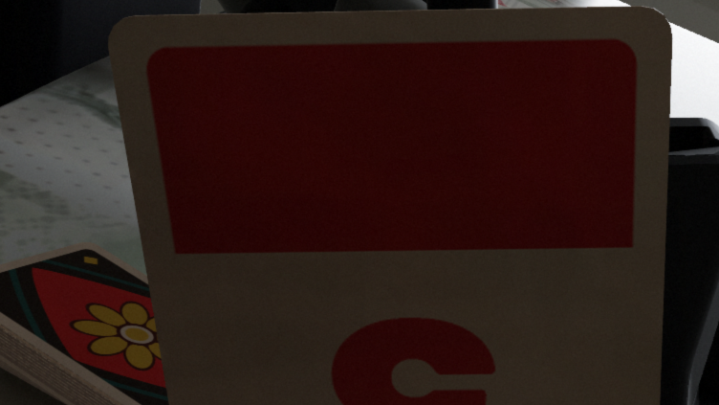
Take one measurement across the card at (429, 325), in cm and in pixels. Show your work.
Actual span ~ 5.4 cm
Edge pixels: (156, 325), (662, 325)
Apparent span = 662 - 156 = 506 px
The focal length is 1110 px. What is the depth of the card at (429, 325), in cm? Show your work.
Depth = focal length * actual span / apparent span = 1110 * 5.4 / 506 = 11.8 cm
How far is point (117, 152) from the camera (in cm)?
46.4
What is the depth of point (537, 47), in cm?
10.6
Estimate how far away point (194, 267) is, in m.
0.116
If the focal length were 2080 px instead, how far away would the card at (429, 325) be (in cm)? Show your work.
Depth = focal length * actual span / apparent span = 2080 * 5.4 / 506 = 22.2 cm
